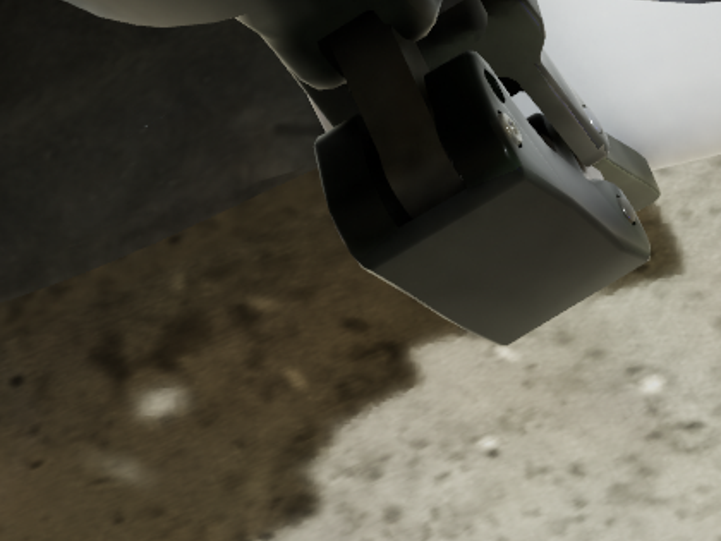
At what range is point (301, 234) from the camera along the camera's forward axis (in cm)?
82.0

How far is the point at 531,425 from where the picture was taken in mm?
781

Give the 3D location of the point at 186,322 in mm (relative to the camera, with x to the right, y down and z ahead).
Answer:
(-33, 10, 810)

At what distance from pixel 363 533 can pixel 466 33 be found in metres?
0.162

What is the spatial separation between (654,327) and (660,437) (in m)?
0.026

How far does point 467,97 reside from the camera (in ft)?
1.937

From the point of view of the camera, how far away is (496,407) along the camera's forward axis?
785mm

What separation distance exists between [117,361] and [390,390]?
0.053 meters

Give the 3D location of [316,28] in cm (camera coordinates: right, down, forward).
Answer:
(-0.6, -3.4, 59.5)

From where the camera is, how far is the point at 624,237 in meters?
0.621

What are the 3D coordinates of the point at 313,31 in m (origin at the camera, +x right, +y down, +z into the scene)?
(-0.007, -0.033, 0.595)

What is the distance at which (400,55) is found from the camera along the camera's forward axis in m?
0.595

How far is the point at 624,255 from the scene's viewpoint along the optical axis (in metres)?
0.623

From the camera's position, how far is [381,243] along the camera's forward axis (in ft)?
1.935

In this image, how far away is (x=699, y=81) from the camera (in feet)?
2.205

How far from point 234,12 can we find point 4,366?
23.7 centimetres
